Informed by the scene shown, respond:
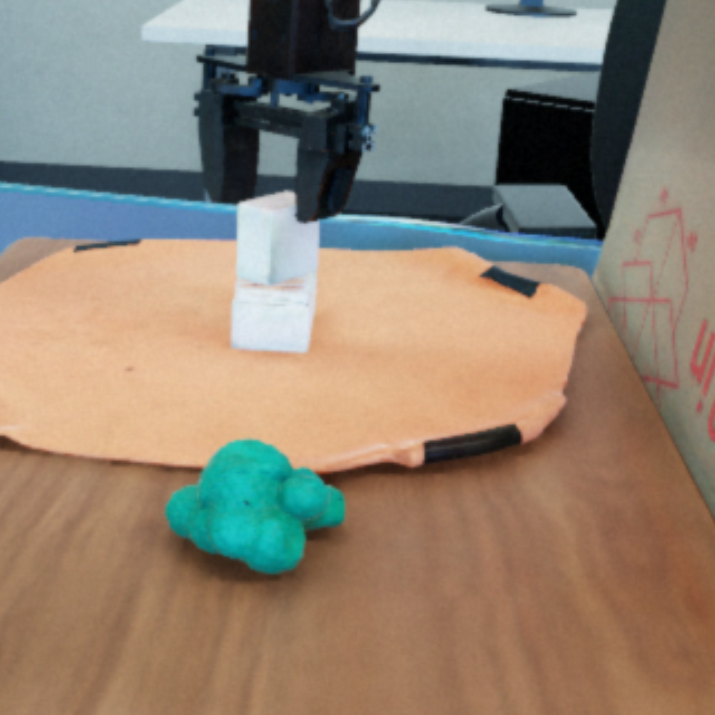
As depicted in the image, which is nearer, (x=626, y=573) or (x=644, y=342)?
(x=626, y=573)

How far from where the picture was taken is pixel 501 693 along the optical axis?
0.344 metres

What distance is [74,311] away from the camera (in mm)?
615

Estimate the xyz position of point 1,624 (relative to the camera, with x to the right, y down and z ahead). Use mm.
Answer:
(-103, 77, 362)

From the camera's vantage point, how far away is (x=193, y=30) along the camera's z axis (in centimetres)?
224.0

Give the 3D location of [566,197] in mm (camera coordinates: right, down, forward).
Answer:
(186, -142, 1136)

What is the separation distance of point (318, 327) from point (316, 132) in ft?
0.368

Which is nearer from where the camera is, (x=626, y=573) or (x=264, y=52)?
(x=626, y=573)

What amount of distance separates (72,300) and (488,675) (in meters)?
0.352

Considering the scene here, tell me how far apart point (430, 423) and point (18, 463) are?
16.2 centimetres

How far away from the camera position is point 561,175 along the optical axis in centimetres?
177.0

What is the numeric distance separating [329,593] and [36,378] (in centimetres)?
20.2

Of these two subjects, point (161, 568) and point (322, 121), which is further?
point (322, 121)

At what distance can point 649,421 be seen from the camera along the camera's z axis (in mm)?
530

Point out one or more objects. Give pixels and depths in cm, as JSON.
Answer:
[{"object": "green toy broccoli", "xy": [269, 523], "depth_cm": 38.7}, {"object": "orange cloth", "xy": [436, 336], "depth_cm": 60.9}]

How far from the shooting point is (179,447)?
474 millimetres

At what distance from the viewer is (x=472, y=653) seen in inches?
14.24

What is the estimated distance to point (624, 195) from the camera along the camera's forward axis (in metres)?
0.697
